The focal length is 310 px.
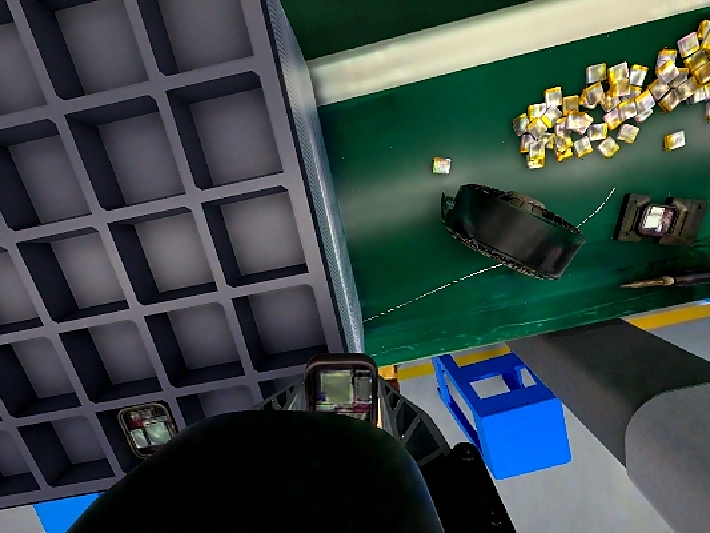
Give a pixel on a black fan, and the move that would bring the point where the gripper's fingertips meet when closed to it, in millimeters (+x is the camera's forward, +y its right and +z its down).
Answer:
(486, 208), offset (109, 119, -111)

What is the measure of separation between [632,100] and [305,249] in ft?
1.301

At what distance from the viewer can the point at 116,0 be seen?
16.3 centimetres

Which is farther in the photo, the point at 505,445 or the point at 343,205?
the point at 505,445

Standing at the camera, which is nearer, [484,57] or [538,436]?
[484,57]

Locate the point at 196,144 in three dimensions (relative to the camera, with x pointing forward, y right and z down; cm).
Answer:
(17.5, -8.9, -6.8)

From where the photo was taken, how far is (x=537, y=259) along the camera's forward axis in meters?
0.255

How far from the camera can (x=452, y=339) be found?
408 millimetres

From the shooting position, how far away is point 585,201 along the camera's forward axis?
0.366 m

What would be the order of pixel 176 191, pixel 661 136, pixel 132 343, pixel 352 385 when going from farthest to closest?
pixel 661 136 → pixel 132 343 → pixel 176 191 → pixel 352 385

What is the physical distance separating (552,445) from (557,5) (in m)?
0.949

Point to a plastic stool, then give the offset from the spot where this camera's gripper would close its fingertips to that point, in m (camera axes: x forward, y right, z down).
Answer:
(514, 443), offset (0.663, 0.428, 0.405)

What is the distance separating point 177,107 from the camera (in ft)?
0.543

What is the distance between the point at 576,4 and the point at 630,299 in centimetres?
34.3

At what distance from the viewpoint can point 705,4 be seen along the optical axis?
0.319m

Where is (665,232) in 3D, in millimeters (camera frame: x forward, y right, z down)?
(366, 366, -39)

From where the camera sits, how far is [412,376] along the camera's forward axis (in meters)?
1.279

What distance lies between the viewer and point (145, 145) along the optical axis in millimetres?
180

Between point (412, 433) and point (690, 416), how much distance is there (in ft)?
1.051
